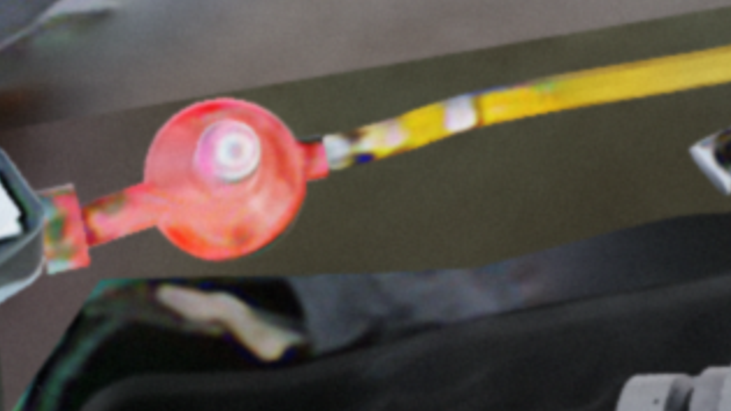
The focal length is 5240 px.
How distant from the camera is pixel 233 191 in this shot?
2482 mm

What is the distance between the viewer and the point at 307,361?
8.313 feet

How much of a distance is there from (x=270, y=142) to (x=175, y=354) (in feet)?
0.37

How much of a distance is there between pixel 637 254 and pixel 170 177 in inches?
9.28

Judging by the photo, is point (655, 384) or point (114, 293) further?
point (114, 293)

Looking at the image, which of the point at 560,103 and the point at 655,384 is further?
the point at 560,103

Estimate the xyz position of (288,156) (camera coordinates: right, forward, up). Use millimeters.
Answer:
(-37, 2509, 23)

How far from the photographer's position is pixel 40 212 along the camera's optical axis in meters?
2.40

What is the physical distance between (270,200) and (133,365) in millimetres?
106

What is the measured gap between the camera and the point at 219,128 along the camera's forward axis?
2.47m

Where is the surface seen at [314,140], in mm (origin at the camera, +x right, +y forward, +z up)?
(-25, 2517, 31)

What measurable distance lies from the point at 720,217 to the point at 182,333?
27.1cm

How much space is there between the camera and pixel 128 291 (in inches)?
99.74

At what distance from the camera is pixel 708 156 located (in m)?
2.30

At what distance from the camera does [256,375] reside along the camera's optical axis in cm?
253.6

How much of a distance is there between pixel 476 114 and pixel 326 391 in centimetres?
16.2

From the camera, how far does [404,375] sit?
2.58 meters

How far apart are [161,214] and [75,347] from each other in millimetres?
80

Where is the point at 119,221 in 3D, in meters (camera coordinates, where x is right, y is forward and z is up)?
(-0.117, 2.494, -0.008)

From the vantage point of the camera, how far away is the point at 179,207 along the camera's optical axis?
2.50 m
